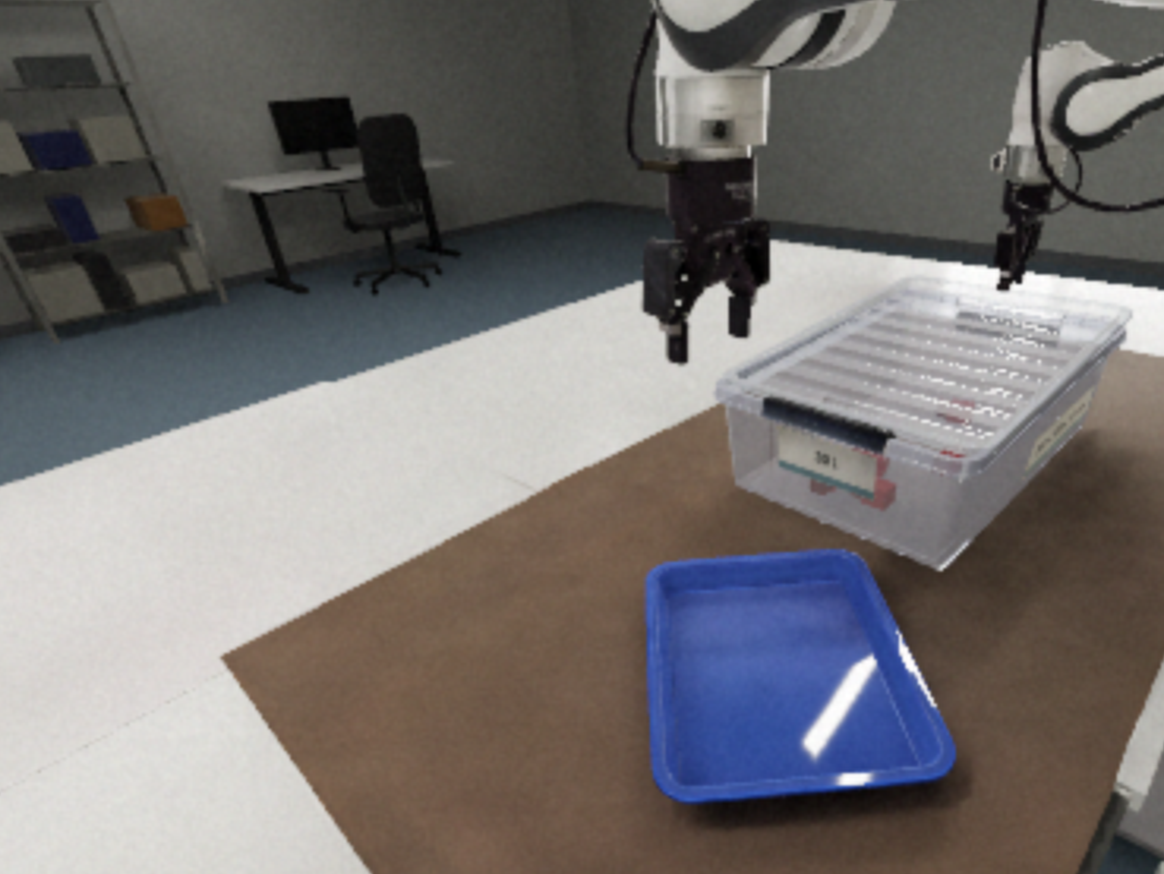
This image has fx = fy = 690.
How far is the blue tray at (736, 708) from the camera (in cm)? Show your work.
True size ≈ 26.9 cm
Opposite edges: (647, 685), (914, 663)
Apparent size = √((914 - 647)² + (685 - 663)²) = 268 px
Distance from the camera = focal length · true size / apparent size = 690 · 26.9 / 268 = 69.3 cm
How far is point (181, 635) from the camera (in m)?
0.837
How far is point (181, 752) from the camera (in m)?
0.691
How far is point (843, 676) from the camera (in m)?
0.730
